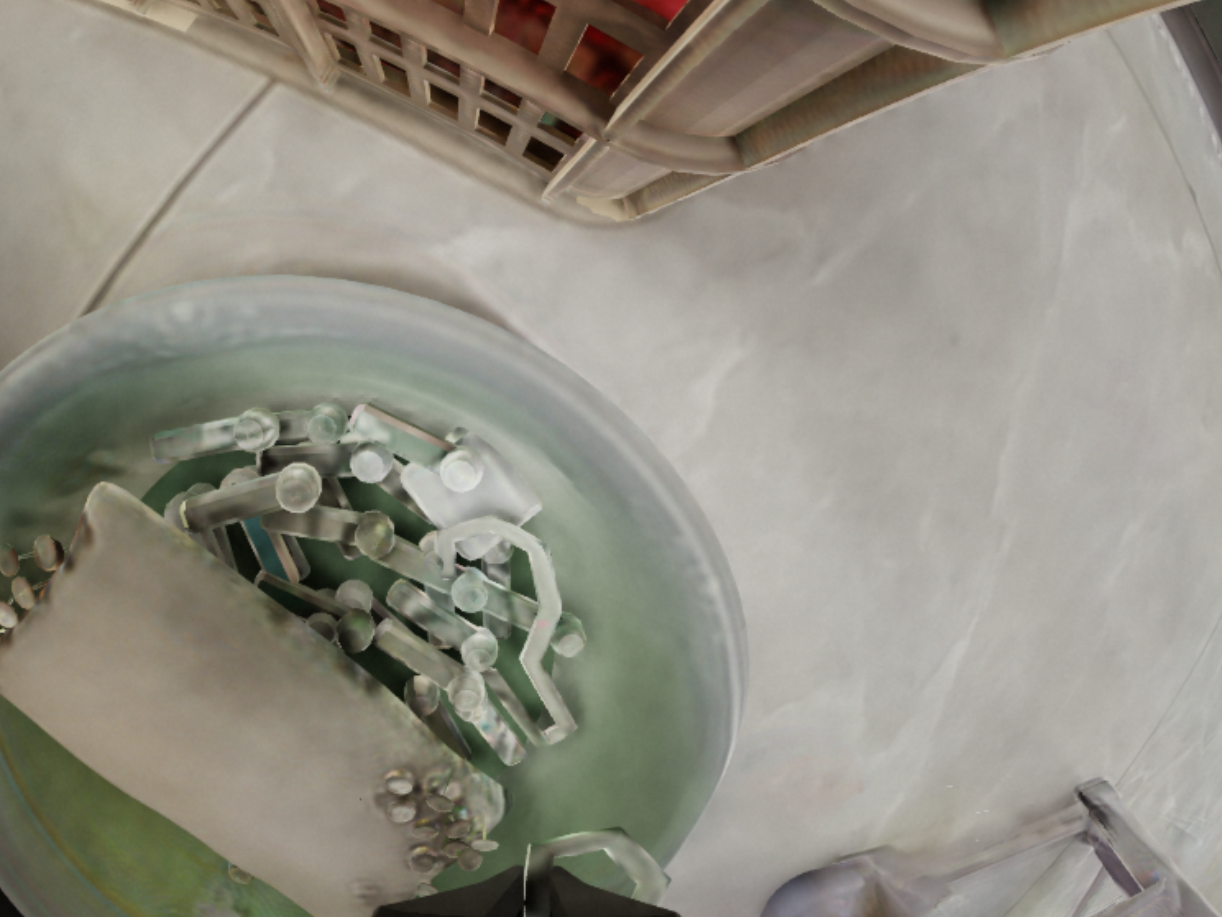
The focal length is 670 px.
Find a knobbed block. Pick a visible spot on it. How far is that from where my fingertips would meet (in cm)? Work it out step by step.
Where the fingertips would meet: at (537, 885), depth ≈ 15.3 cm
Knobbed block: at (460, 694), depth ≈ 23.2 cm
Forward = object depth - fingertip depth = 23.2 - 15.3 = 7.9 cm
Right of the fingertips ≈ -3.0 cm
Down from the fingertips ≈ -2.6 cm
Total distance = √(forward² + right² + down²) = √(7.9² + (-3.0)² + (-2.6)²) = 8.8 cm
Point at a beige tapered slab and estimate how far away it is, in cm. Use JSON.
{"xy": [150, 663], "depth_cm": 17.4}
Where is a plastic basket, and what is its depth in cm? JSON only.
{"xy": [799, 35], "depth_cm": 8.5}
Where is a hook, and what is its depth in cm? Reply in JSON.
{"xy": [552, 607], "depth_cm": 23.5}
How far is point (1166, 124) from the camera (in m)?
0.30
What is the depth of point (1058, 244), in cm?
28.9
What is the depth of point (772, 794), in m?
0.31
